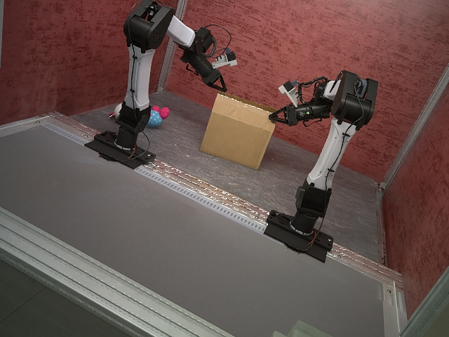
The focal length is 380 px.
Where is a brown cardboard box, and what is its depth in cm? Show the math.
Position in the image: (231, 114)
Opposite edges: (209, 120), (270, 140)
Apparent size = sqrt((270 - 209)^2 + (140 - 120)^2) = 64 px
Real size: about 23.1 cm
Depth = focal length * real size / apparent size = 380 * 23.1 / 64 = 137.2 cm
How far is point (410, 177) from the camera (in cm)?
144.2
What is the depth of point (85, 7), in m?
1.246
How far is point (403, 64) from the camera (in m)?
1.573
